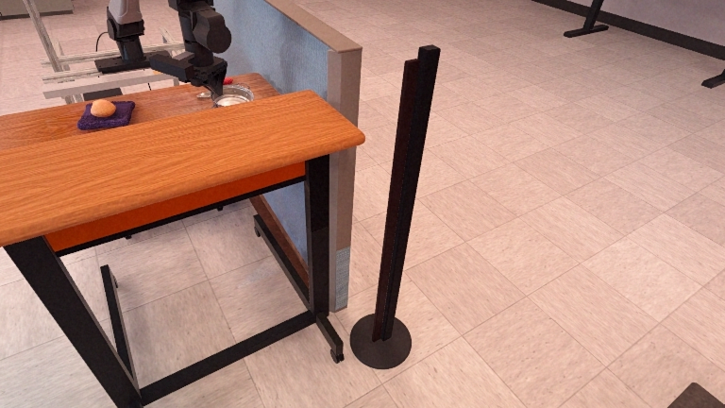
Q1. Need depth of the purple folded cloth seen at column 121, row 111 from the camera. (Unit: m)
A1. 0.97 meters

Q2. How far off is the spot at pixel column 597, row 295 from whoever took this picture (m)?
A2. 1.45 meters

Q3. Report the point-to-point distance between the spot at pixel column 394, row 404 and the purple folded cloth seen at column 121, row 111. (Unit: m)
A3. 1.01 meters

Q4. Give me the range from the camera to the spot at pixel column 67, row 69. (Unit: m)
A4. 1.43 meters

